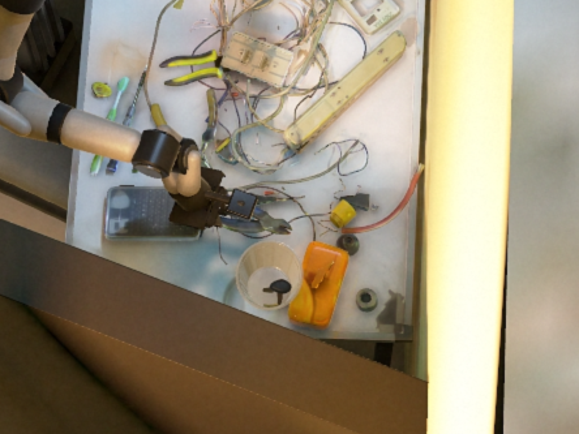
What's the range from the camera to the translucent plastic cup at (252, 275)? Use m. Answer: The translucent plastic cup at (252, 275) appears at a camera distance of 3.71 meters.
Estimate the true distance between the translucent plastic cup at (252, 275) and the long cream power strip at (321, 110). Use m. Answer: The real-world distance between the translucent plastic cup at (252, 275) and the long cream power strip at (321, 110) is approximately 0.30 meters.
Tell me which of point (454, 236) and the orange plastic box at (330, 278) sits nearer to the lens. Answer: In this photo, of point (454, 236) and the orange plastic box at (330, 278), the one closer to the camera is point (454, 236).
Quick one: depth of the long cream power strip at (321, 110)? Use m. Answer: The long cream power strip at (321, 110) sits 3.74 meters from the camera.
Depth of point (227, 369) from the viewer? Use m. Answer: Point (227, 369) has a depth from the camera of 3.20 meters.
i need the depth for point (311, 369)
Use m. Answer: The distance between the lens and point (311, 369) is 3.21 meters.
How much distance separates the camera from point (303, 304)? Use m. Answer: Point (303, 304) appears at a camera distance of 3.65 meters.
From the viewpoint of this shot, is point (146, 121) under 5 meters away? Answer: Yes
